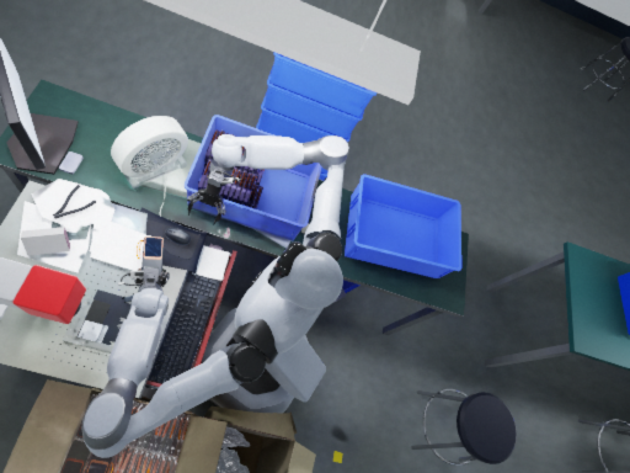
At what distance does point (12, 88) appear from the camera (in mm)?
1350

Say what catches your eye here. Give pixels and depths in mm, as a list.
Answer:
- bin (432, 227): 2045 mm
- small box (57, 240): 1453 mm
- red edged keyboard tray (198, 359): 1533 mm
- white desk fan (129, 150): 1502 mm

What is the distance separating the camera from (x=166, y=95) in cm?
279.5

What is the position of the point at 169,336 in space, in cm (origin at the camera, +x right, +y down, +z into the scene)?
(-54.3, 37.4, 155.0)

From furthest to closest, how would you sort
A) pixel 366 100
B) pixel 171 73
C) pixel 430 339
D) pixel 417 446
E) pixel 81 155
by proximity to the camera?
pixel 171 73, pixel 430 339, pixel 417 446, pixel 366 100, pixel 81 155

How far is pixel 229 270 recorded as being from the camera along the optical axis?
1.694m

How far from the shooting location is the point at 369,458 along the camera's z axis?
2259 mm

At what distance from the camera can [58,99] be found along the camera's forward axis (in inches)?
69.71

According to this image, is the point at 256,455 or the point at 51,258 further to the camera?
the point at 256,455

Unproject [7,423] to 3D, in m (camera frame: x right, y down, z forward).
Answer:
(-1.397, 0.848, 1.894)

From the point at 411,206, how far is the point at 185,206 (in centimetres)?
103.9

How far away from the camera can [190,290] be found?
5.368ft

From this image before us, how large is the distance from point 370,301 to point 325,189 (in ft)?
4.667

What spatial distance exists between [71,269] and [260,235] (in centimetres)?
70.9

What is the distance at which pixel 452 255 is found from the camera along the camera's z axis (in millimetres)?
1862

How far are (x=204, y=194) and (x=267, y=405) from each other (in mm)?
1089

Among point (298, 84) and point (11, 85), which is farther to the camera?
point (298, 84)

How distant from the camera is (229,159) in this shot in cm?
131.9
